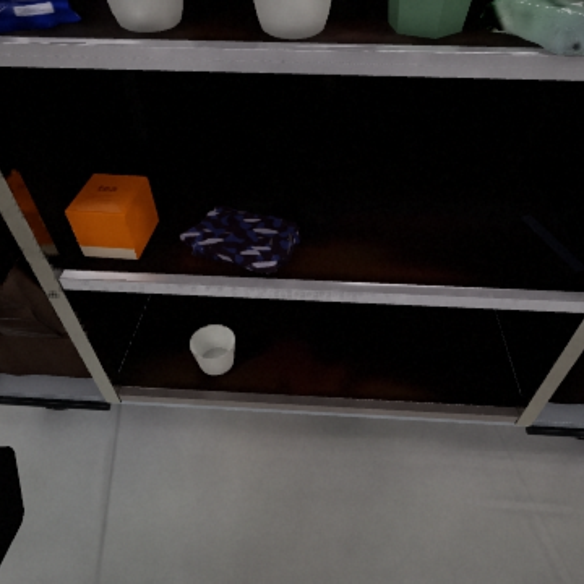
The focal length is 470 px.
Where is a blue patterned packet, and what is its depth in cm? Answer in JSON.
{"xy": [242, 236], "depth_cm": 66.4}
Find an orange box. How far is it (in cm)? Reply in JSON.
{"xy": [99, 214], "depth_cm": 60.7}
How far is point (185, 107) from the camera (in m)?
0.876
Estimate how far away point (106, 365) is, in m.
0.785
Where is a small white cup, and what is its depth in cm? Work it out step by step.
Position in the image: (211, 347)
Edge pixels: (212, 324), (212, 374)
Apparent span = 374 - 324 = 50 px
True span ≈ 9.4 cm
Depth = focal length · true span / apparent span = 470 · 9.4 / 50 = 88.4 cm
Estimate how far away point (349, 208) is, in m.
0.749
